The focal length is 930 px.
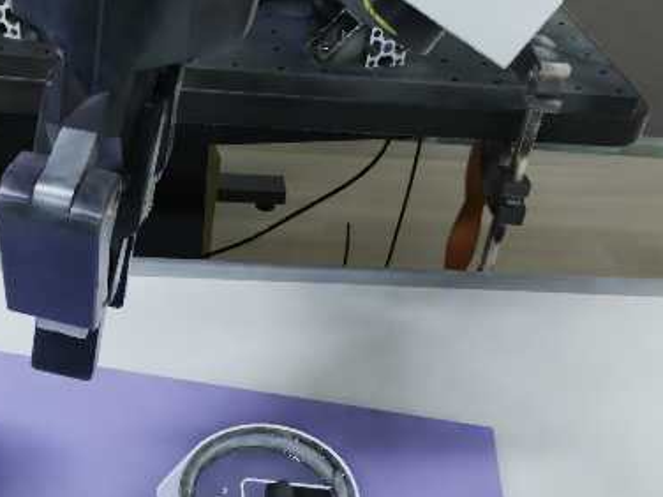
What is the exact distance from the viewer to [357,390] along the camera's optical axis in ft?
1.688

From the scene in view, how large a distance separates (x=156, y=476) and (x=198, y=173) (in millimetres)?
303

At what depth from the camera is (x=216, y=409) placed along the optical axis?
0.482 metres

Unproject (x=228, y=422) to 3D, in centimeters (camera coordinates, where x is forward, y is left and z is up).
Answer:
(47.6, 5.3, -9.0)

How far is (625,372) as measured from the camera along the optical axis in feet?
1.843

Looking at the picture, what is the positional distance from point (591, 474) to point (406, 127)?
26.6cm

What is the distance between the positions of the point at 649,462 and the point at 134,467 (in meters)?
0.271

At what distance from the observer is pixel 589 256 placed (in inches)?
78.57

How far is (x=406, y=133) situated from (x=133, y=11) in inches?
16.88

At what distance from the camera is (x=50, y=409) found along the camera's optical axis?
464mm

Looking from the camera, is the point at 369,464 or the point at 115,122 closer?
the point at 115,122

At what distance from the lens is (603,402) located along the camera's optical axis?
53.7 cm

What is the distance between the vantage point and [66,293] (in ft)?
0.828

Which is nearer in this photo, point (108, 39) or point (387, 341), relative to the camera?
point (108, 39)

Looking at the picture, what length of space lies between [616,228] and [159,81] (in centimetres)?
194.7

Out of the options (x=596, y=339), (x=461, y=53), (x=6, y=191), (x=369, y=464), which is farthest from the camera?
(x=461, y=53)

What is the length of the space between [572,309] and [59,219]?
44.3cm

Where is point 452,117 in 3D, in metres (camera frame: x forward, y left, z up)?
(0.642, -0.083, 0.090)

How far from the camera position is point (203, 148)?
68.1 cm

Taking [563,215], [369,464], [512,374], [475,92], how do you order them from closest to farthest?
[369,464] < [512,374] < [475,92] < [563,215]

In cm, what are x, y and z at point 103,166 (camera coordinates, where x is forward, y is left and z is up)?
(25.6, 6.4, 2.3)

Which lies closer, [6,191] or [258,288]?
[6,191]

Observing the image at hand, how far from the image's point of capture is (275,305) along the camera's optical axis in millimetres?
564
